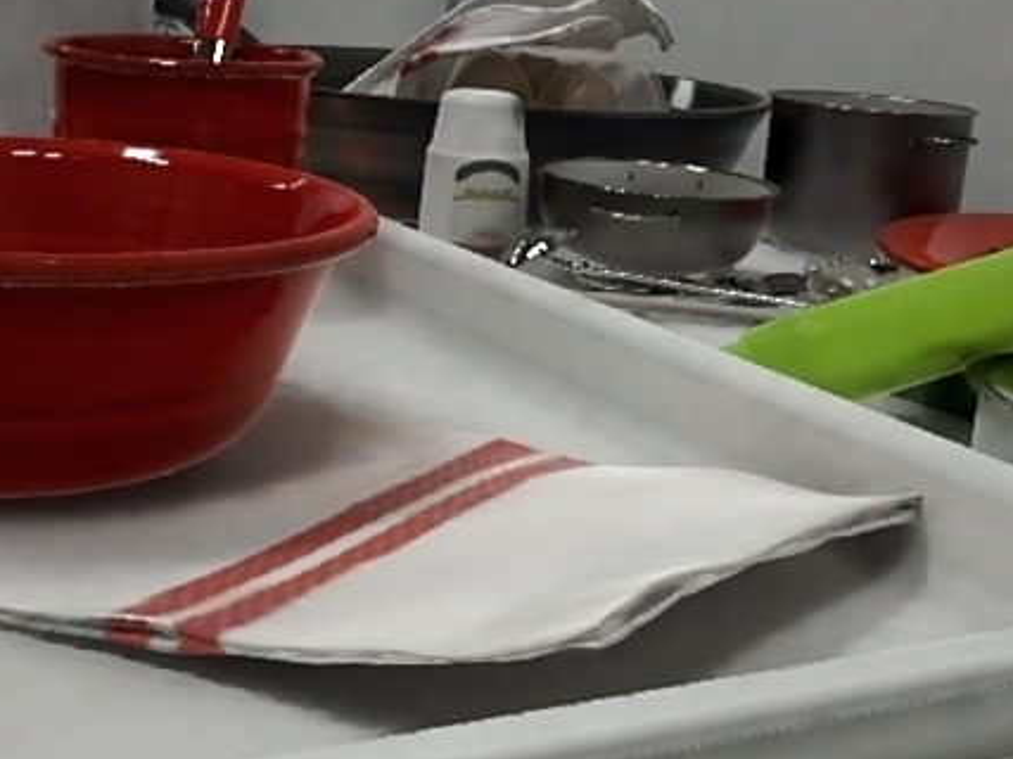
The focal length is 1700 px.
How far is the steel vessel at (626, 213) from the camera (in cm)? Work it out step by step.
Actual size ≈ 8.6 cm
Opposite edges: (538, 199), (761, 236)
Size in the image = √((761 - 538)² + (236 - 199)²) = 226 px
Depth = focal length · actual size / size in the image = 1700 · 8.6 / 226 = 64.7 cm
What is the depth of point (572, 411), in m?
0.455
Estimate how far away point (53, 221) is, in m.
0.443
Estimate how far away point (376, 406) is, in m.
0.449
